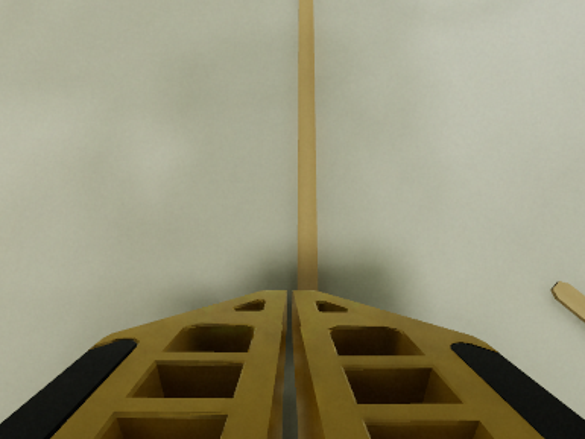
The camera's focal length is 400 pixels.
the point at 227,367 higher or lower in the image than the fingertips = lower
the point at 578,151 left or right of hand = right
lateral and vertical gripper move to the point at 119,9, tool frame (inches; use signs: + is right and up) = -2, 2
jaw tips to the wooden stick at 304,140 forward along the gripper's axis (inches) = 2
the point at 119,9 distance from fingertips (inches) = 5
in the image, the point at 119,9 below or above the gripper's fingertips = above
